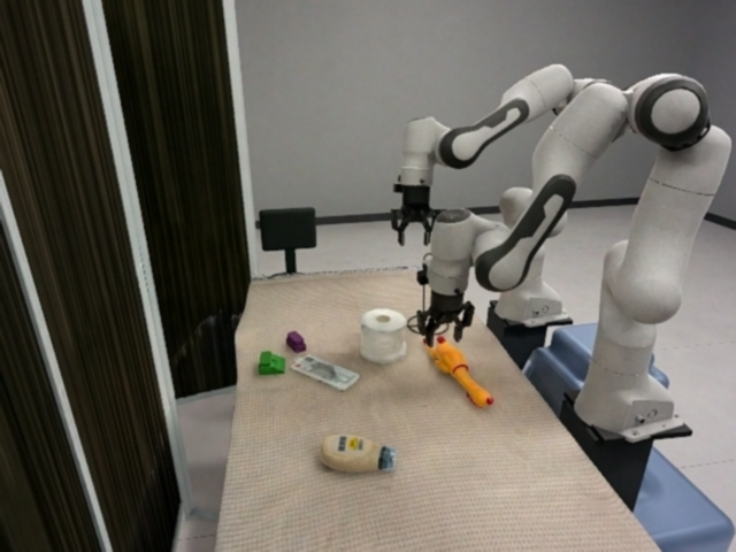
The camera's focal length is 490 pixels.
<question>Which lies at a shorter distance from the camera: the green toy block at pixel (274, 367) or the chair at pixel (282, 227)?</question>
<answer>the green toy block</answer>
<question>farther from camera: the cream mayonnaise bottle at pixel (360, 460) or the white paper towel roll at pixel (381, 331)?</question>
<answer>the white paper towel roll</answer>
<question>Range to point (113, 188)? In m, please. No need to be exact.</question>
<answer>roughly 1.2 m</answer>
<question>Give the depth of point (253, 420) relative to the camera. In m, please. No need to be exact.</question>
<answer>roughly 1.1 m</answer>
